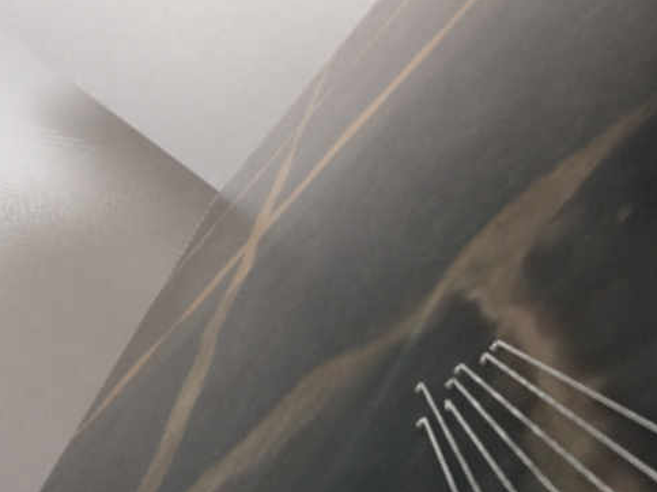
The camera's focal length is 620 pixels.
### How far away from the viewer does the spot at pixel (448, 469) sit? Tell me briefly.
Maybe 28.3 cm.

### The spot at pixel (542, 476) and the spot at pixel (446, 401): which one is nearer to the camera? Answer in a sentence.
The spot at pixel (542, 476) is the nearer one.

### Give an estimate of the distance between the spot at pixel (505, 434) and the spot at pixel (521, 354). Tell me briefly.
Approximately 3.9 cm.

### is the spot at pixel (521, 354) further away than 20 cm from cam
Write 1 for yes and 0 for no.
1

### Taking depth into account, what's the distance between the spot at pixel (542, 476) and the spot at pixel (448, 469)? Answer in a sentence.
I'd say 5.5 cm.

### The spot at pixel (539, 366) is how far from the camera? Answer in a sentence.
It's about 27.5 cm away.

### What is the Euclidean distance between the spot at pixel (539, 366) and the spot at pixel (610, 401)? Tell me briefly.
Just about 4.5 cm.

